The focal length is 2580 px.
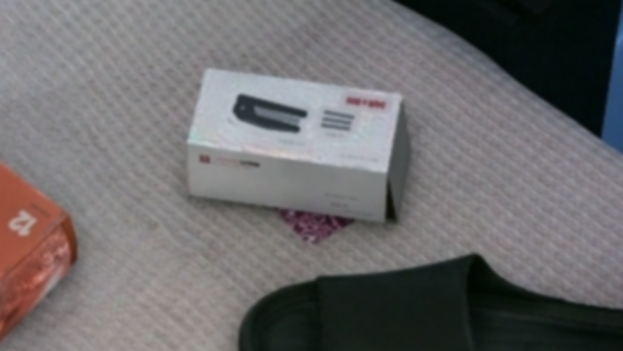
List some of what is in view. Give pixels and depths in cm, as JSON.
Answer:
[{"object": "white box", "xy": [348, 144], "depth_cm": 160.9}]

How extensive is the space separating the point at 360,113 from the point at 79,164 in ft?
0.624

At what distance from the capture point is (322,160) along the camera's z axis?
1601 mm

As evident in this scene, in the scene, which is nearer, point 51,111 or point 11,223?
point 11,223

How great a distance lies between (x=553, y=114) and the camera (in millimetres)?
1695

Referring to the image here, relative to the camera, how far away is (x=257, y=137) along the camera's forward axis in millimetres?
1611

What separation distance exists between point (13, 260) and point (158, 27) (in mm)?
244

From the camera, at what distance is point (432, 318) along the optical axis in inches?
60.18

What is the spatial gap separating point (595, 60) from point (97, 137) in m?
0.422

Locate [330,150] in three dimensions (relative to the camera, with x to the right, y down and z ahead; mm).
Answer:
(12, -16, 1606)

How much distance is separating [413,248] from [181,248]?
0.147m

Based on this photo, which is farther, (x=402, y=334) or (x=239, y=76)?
(x=239, y=76)

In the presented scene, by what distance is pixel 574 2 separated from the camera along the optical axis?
181.4 centimetres

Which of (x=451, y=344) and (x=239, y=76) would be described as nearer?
(x=451, y=344)

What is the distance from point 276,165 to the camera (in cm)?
161.1

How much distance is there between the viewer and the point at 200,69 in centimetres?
171.8

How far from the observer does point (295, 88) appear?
163.4cm

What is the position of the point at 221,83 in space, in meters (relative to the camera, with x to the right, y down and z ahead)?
(-0.057, -0.058, 1.637)
